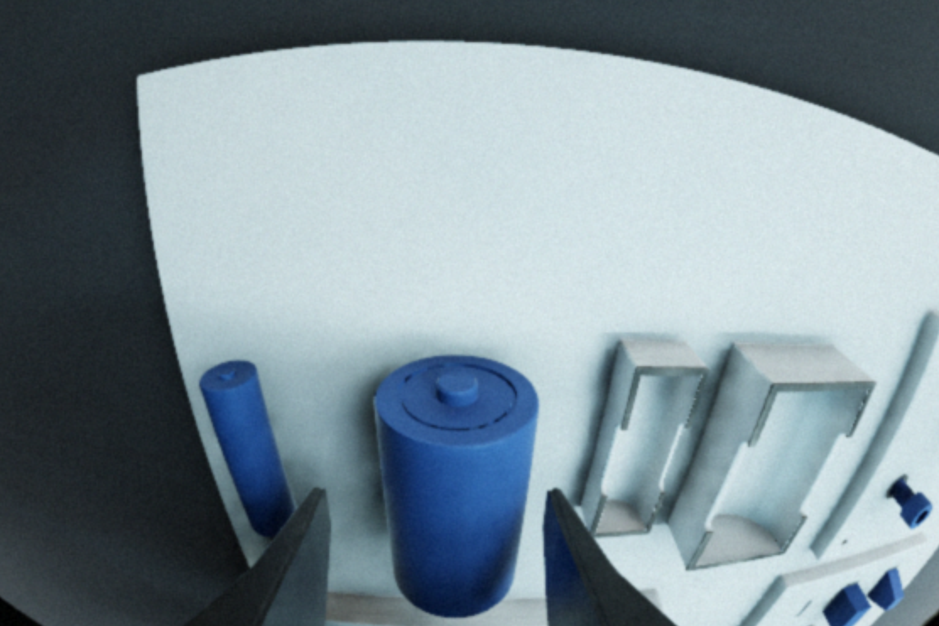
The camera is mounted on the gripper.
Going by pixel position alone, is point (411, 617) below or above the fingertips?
In the photo, point (411, 617) is below the fingertips.
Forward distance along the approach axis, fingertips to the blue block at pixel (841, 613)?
About 1.9 cm along the axis.
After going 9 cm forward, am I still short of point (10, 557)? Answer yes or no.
no
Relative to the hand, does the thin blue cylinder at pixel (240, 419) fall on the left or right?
Looks like left.
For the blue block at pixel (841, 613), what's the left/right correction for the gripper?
Roughly 19.5 cm to the right for the blue block at pixel (841, 613).
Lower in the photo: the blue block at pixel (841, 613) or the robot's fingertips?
The blue block at pixel (841, 613) is lower in the photo.
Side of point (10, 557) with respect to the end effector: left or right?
Left, judging by the image.
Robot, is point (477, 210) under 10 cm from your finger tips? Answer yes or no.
yes
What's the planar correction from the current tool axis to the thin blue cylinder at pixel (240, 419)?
The in-plane displacement from the gripper axis to the thin blue cylinder at pixel (240, 419) amounts to 4.5 cm to the left and 1.9 cm up.
